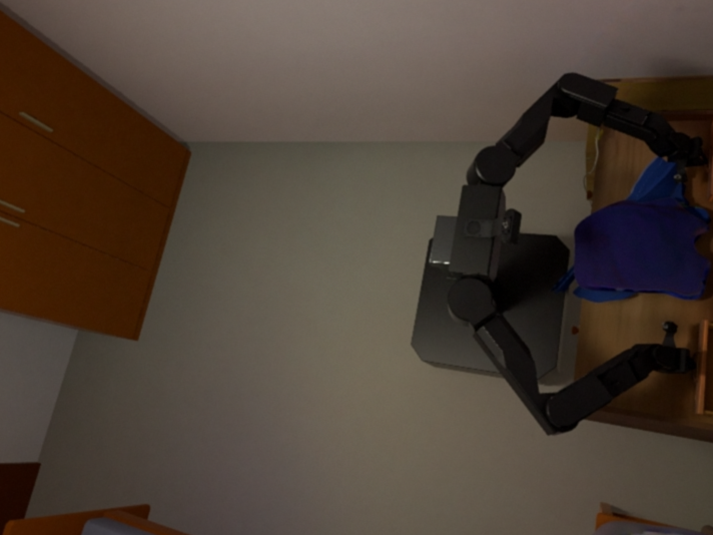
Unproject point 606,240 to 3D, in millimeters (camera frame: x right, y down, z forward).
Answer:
(751, -79, 1677)

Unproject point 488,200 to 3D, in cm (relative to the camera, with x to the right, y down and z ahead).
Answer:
(37.3, -18.6, 157.5)

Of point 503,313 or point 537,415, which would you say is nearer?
point 537,415

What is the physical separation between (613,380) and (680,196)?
25.59 inches

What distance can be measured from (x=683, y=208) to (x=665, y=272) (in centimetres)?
20.3

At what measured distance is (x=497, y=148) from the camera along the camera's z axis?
161.8cm

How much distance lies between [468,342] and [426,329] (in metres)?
0.192

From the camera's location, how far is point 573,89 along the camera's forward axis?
65.61 inches

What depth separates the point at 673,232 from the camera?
1638mm

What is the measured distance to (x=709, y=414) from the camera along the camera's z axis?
5.029 ft

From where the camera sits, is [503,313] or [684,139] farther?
[503,313]

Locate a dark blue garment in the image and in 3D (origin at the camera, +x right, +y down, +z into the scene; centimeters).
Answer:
(657,246), at (88.5, -6.0, 164.1)

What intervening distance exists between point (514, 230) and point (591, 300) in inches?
18.42

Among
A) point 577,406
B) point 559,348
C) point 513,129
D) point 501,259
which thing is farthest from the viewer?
point 501,259

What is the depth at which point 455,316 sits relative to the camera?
5.017 feet

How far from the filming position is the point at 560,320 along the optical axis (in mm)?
2248

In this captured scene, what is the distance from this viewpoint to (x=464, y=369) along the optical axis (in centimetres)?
240.8

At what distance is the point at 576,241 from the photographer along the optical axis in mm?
1721
